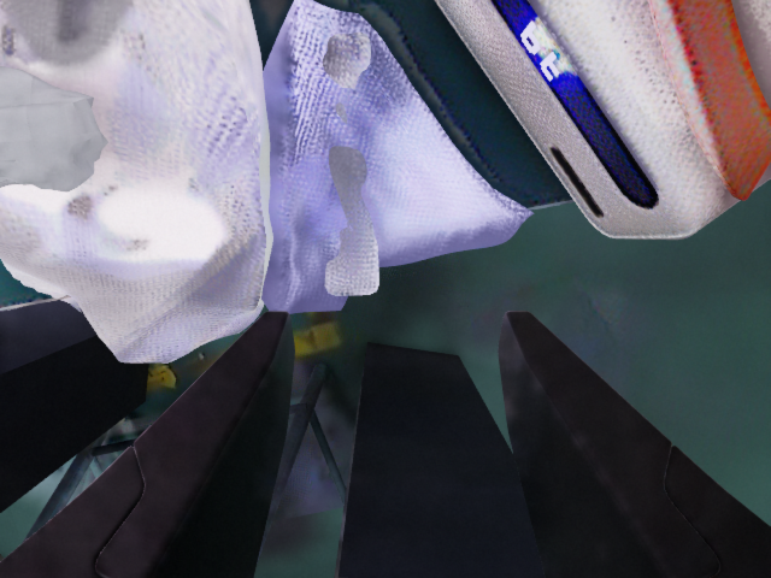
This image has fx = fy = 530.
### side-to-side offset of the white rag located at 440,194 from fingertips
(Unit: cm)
2.3 centimeters right, approximately.

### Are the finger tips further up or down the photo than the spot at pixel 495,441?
In the photo, the finger tips appear further up.

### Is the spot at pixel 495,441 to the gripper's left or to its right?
Going by the photo, right.

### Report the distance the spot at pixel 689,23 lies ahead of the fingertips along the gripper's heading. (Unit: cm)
Something like 9.3 centimeters.

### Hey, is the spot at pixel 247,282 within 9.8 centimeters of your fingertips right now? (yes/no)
No

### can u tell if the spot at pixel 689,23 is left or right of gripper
Right for the spot at pixel 689,23.

